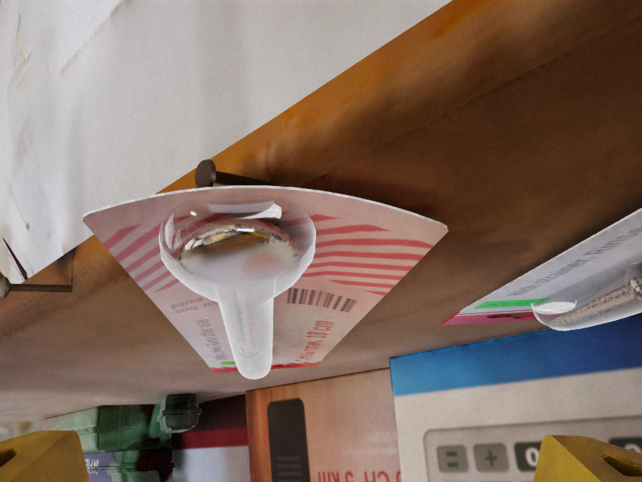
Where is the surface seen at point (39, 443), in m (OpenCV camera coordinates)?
(-0.040, 0.029, 0.085)

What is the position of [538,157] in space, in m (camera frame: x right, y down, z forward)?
(0.035, -0.014, 0.100)

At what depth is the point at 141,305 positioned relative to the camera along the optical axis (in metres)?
0.18

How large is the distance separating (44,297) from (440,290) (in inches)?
4.98

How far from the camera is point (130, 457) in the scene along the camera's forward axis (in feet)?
1.63

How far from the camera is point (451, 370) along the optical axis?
0.937 ft

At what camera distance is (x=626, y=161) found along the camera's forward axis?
99 mm

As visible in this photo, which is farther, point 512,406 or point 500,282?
point 512,406

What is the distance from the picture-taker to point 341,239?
0.366ft

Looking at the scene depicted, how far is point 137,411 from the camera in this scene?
518mm

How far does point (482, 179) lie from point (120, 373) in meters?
0.24

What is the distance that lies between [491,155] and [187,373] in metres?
0.26

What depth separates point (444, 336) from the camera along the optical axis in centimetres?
25.6

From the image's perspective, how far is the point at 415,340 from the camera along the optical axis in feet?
0.86

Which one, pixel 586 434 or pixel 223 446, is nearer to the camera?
pixel 586 434

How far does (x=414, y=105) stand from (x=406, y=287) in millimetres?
78
